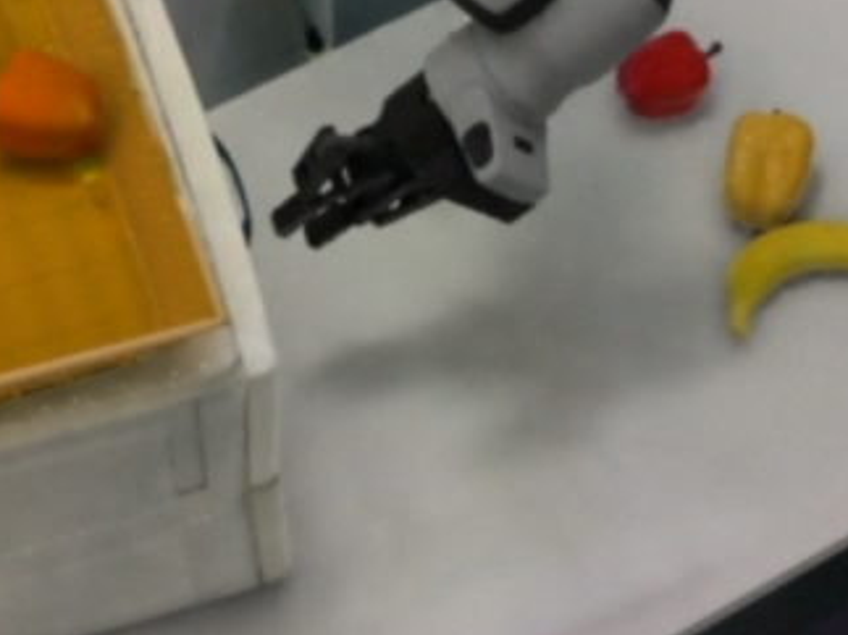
Please work out how wide the yellow bell pepper located at 767,192 is. Answer in meters. Leave out the unit.
Answer: 0.07
